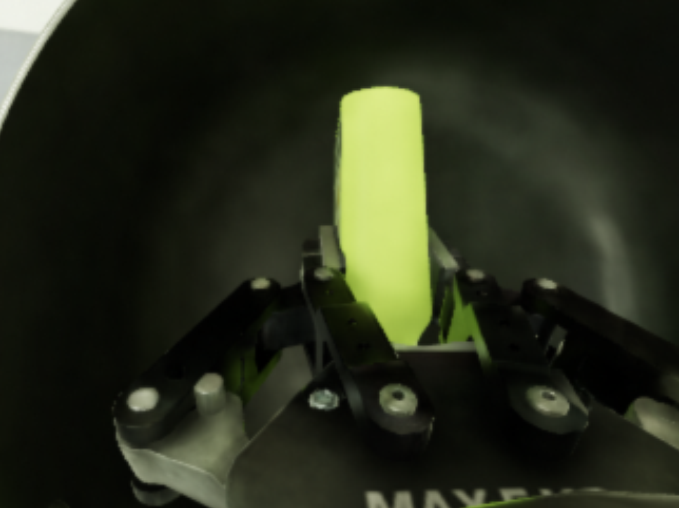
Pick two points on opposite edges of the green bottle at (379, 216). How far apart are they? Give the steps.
Actual span ≈ 3.0 cm
Edge pixels: (335, 219), (425, 214)
Span in the image = √((425 − 335)² + (219 − 214)²) = 90 px
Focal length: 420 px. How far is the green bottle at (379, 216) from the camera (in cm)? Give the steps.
Depth = focal length × actual span / span in the image = 420 × 3.0 / 90 = 14.0 cm
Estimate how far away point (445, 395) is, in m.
0.086
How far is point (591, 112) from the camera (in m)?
0.179
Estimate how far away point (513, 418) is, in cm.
7.3
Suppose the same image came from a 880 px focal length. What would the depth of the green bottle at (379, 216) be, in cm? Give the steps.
Depth = focal length × actual span / span in the image = 880 × 3.0 / 90 = 29.3 cm
